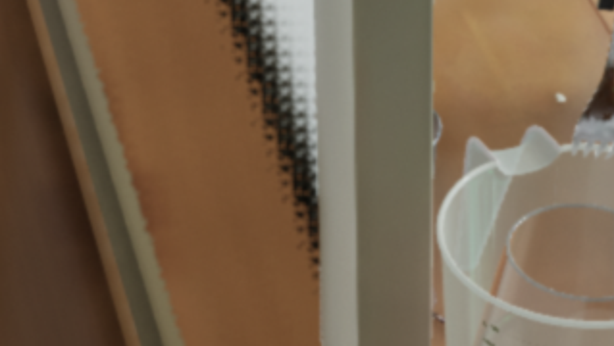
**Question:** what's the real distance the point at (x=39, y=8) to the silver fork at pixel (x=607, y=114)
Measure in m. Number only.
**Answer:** 0.44

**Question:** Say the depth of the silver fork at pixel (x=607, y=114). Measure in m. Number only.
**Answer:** 1.12

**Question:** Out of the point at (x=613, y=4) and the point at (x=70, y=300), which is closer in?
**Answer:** point at (x=613, y=4)

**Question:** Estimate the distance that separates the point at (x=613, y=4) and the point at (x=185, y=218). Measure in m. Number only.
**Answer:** 0.19

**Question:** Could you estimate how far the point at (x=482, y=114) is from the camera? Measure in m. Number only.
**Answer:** 1.45

